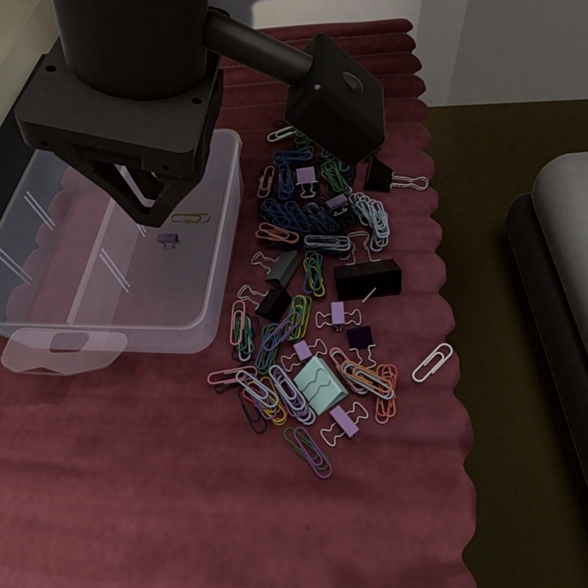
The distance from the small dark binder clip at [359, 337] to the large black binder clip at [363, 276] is 3.6 centimetres.
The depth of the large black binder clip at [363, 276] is 26.8 centimetres.
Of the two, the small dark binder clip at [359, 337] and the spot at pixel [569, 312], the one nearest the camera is the small dark binder clip at [359, 337].
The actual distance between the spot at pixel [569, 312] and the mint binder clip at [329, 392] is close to 41.8 centimetres.
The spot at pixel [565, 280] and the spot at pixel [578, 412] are 14.4 centimetres apart.
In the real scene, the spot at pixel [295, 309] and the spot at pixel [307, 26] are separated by 30.5 centimetres, point to point.
